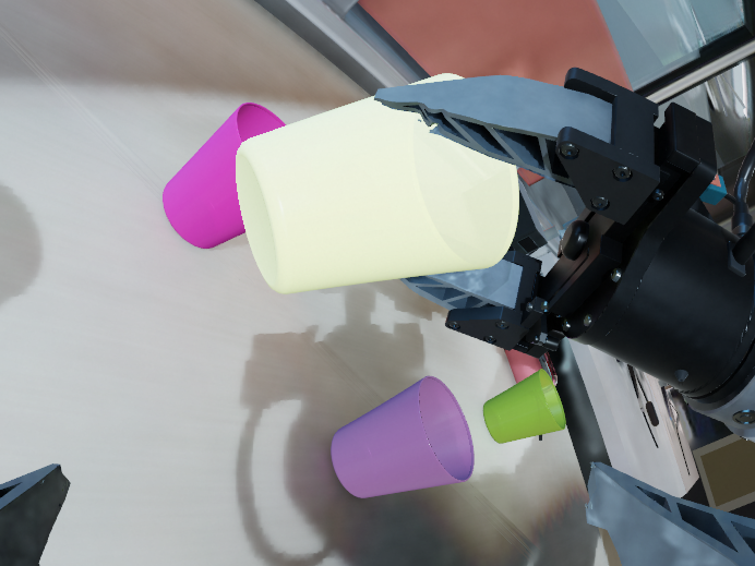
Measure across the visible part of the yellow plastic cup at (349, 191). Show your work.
Real size: about 9.8 cm
Endpoints: (240, 206), (517, 170)
Apparent size = sqrt((517 - 240)^2 + (206 - 170)^2) = 279 px
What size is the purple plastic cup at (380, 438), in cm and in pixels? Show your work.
Real size: about 10.2 cm
Endpoints: (330, 447), (467, 425)
Apparent size = sqrt((467 - 330)^2 + (447 - 425)^2) = 139 px
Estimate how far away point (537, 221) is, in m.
1.036
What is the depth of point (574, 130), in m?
0.165
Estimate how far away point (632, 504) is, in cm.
7.6
